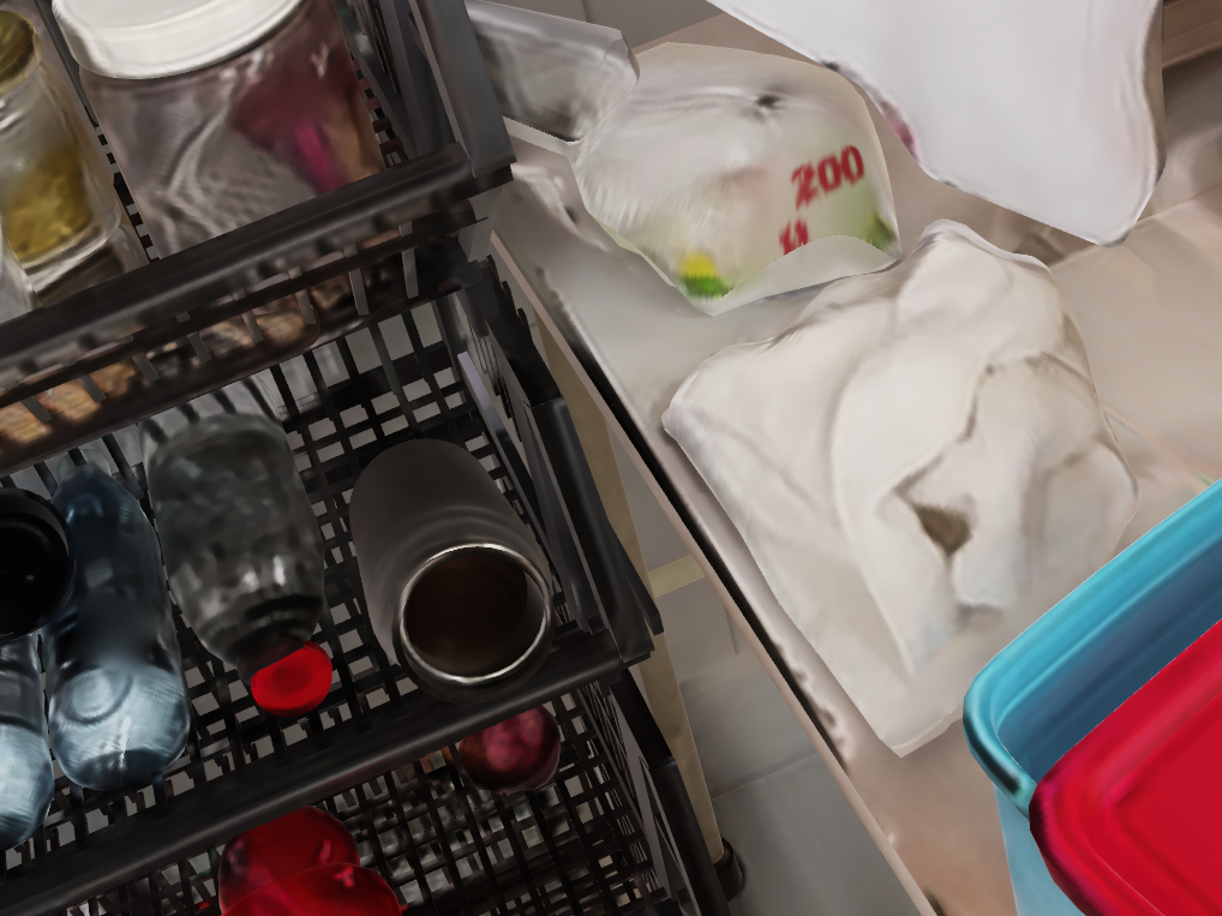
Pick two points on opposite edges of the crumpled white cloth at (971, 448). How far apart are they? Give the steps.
True size ≈ 13.9 cm
Opposite edges: (767, 583), (1091, 369)
Apparent size = √((1091 - 767)² + (583 - 369)²) = 388 px
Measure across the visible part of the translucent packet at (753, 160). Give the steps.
True size ≈ 13.2 cm
Opposite edges: (585, 208), (875, 127)
Apparent size = √((875 - 585)² + (208 - 127)²) = 301 px
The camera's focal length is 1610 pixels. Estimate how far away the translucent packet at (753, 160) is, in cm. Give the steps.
Distance = focal length × true size / apparent size = 1610 × 13.2 / 301 = 70.6 cm
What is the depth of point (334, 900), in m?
0.858
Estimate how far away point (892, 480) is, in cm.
51.1
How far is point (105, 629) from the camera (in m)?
0.746
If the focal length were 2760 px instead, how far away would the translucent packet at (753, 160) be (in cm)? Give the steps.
Distance = focal length × true size / apparent size = 2760 × 13.2 / 301 = 121.0 cm
